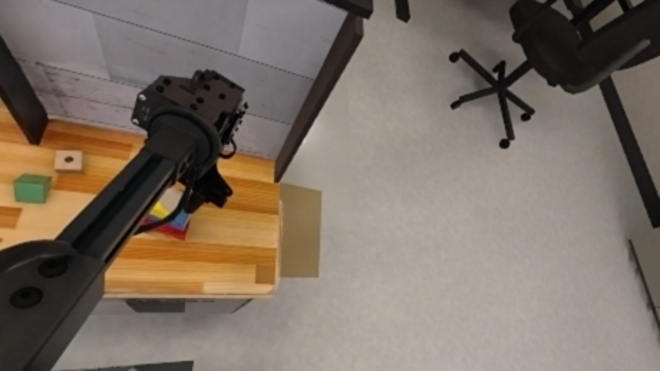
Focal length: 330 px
Operator: Less than 37 inches between the lens and the green wedge block near (x=33, y=189)? Yes or no?
Robot: Yes.
Operator: Which one is closer up, the spot at (x=58, y=111) or the spot at (x=434, y=131)?
Robot: The nearer one is the spot at (x=58, y=111).
Operator: So how far away from us is the spot at (x=411, y=172) in this picture? Use inches.
Robot: The spot at (x=411, y=172) sits about 58.8 inches away.
Operator: How far back is the spot at (x=522, y=215) relative to the spot at (x=215, y=209), as seen by the camera? Use inches.
Robot: 42.9 inches farther.
Operator: What distance is the spot at (x=438, y=354) from the camera at? Use inches.
Robot: About 46.3 inches.
Operator: How far is the spot at (x=411, y=172) away from the green wedge block near (x=33, y=189)? Use inches.
Robot: Looks like 49.7 inches.
Operator: How far into the scene is the spot at (x=316, y=78), counting from the camera? Use inches.
Robot: Depth: 17.7 inches.
